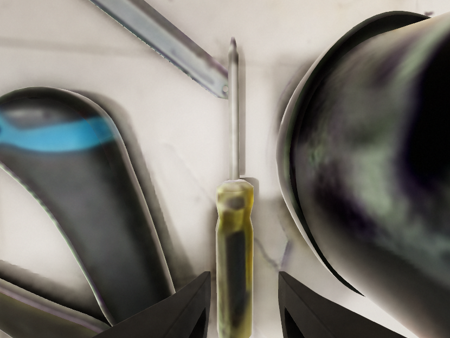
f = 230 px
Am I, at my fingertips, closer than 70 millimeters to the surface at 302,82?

no

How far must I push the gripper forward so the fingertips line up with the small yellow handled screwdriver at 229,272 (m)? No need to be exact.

roughly 0.01 meters

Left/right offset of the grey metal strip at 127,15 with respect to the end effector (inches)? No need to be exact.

2 inches to the left

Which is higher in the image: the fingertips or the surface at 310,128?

the surface at 310,128

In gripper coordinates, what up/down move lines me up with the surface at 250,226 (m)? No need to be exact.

0.02 meters up

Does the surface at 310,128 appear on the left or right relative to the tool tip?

right

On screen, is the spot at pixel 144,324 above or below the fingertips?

below

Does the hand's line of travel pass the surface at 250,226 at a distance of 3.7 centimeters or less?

yes

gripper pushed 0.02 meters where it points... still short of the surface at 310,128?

no

